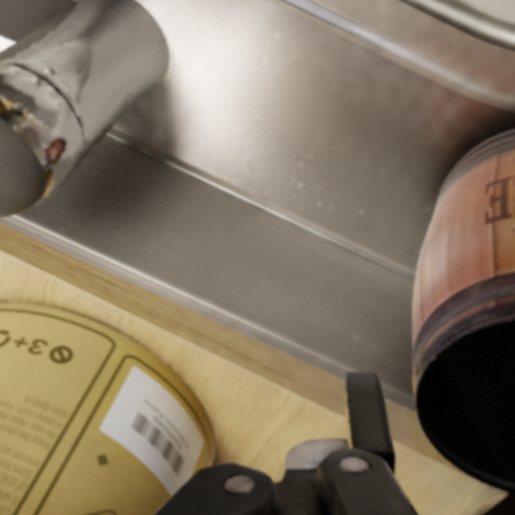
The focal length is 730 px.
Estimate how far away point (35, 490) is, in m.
0.314
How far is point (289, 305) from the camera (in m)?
0.295
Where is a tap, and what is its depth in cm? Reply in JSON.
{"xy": [93, 56], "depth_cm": 24.6}
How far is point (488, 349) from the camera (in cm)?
30.1
